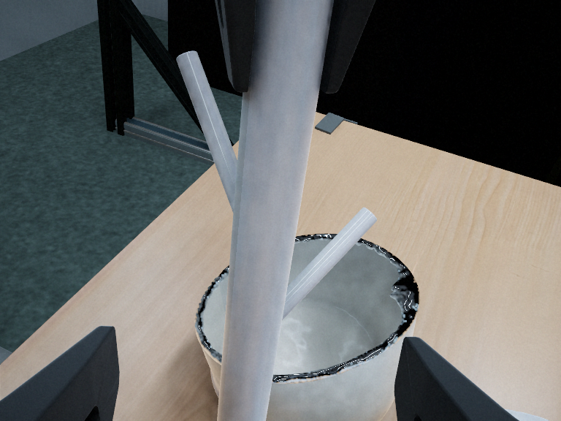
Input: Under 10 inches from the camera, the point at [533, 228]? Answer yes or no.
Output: no
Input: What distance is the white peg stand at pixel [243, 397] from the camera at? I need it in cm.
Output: The depth of the white peg stand at pixel [243, 397] is 23.1 centimeters.
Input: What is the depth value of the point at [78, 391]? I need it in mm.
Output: The camera sees the point at [78, 391] at a depth of 93 millimeters.
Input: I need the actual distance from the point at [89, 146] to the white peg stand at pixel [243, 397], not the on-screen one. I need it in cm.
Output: The Euclidean distance from the point at [89, 146] to the white peg stand at pixel [243, 397] measures 158.7 centimeters.
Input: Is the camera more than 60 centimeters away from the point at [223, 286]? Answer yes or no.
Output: no
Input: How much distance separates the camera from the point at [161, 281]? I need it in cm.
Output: The z-distance from the camera to the point at [161, 281] is 46.6 centimeters.
